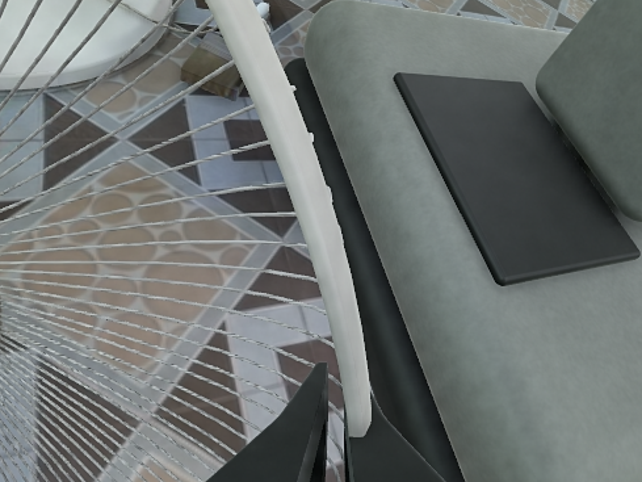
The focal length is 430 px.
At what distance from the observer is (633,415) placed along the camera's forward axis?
0.834 ft

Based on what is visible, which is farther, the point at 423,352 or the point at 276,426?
the point at 423,352

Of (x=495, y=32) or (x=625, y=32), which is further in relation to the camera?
(x=495, y=32)

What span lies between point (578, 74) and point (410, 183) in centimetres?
17.1

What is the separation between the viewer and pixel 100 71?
525 mm

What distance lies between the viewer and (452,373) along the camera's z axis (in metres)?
0.271

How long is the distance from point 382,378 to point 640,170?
0.246m

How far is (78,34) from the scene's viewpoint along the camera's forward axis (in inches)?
20.08

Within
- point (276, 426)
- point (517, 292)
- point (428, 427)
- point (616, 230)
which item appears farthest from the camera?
point (616, 230)

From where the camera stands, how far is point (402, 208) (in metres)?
0.313

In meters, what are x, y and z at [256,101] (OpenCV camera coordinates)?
(-0.009, -0.019, 0.060)

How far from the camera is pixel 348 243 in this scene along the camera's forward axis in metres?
0.381

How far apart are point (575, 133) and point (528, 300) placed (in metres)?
0.162

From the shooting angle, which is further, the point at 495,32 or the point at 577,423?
the point at 495,32

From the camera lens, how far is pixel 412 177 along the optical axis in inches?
12.44

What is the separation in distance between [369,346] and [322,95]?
0.767 ft

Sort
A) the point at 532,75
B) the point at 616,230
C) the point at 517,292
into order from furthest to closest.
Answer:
the point at 532,75, the point at 616,230, the point at 517,292

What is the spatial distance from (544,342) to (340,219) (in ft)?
0.635

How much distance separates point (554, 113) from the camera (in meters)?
0.362

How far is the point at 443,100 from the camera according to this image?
0.354m

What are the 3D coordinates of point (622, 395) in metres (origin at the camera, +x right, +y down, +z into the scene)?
(0.185, 0.095, 0.259)

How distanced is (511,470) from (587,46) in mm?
311

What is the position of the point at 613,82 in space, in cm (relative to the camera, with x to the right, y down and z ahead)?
(22.1, -12.0, 30.8)
